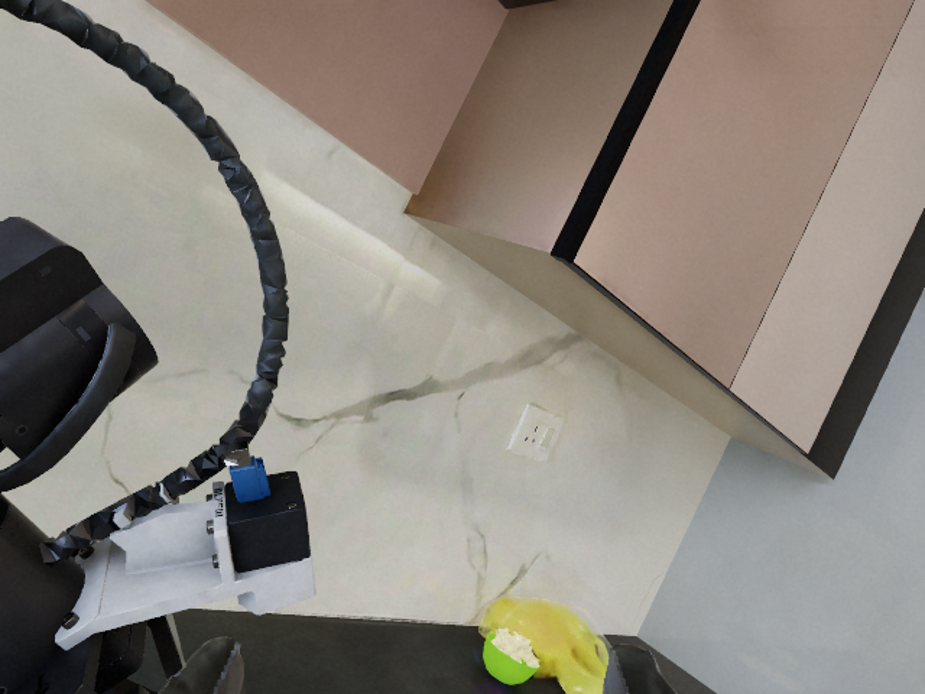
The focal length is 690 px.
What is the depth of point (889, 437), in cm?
159.3
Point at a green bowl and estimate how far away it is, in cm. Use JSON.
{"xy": [505, 667], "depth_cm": 109.8}
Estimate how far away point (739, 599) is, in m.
1.68
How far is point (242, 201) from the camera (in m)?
0.26
